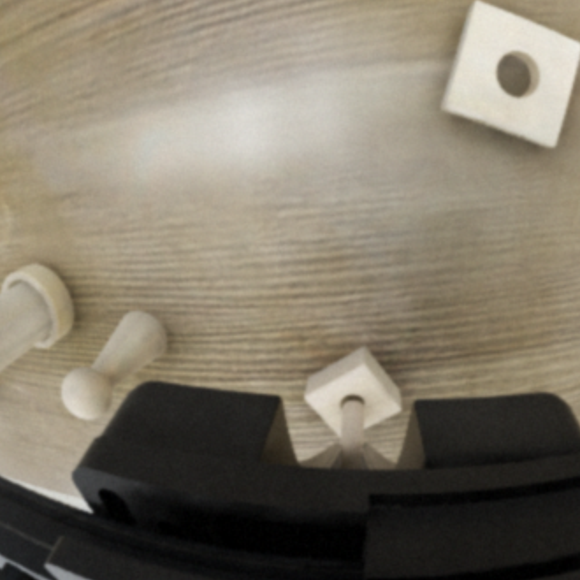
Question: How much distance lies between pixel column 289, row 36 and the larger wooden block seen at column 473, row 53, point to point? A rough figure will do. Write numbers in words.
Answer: seven centimetres

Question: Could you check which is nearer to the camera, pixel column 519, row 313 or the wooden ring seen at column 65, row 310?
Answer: pixel column 519, row 313

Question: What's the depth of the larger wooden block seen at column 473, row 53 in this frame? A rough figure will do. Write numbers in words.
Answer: twelve centimetres

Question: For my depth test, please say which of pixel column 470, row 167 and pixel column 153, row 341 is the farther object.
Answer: pixel column 153, row 341

